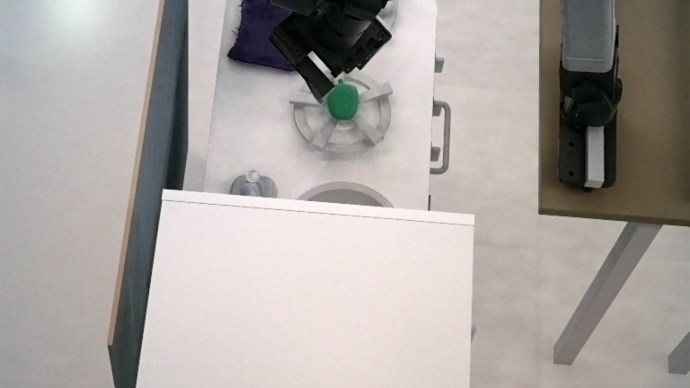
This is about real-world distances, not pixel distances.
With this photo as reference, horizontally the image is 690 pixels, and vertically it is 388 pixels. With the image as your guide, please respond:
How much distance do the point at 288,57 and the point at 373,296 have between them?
1.426ft

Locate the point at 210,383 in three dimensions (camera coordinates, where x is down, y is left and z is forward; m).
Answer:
(0.175, 0.124, 1.217)

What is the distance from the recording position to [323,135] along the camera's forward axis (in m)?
1.726

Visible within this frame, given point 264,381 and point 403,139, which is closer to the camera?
point 264,381

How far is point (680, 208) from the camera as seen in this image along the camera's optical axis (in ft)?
5.326

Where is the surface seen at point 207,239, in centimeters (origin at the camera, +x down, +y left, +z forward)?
(4.4, 13.4, 127.8)

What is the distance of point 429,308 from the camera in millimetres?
1259

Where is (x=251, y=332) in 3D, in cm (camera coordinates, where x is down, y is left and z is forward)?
(13.1, 8.8, 124.0)

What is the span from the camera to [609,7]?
140.4 cm

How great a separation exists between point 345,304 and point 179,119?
77.8 cm

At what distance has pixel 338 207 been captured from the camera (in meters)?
1.300

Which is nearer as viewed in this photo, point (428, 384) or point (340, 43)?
point (428, 384)

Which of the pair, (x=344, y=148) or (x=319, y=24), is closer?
(x=319, y=24)

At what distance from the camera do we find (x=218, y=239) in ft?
4.196

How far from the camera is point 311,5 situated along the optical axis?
1489 millimetres

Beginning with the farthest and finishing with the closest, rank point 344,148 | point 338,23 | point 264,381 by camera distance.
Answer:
point 344,148 > point 338,23 > point 264,381

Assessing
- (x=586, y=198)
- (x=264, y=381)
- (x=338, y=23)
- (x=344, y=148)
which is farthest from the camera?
(x=344, y=148)

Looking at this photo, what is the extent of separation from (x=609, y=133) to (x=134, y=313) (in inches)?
24.28

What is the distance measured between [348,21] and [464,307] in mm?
402

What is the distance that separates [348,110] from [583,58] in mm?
362

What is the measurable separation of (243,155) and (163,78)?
0.667ft

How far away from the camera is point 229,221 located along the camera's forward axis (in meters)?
1.288

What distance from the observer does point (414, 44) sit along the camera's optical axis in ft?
5.977
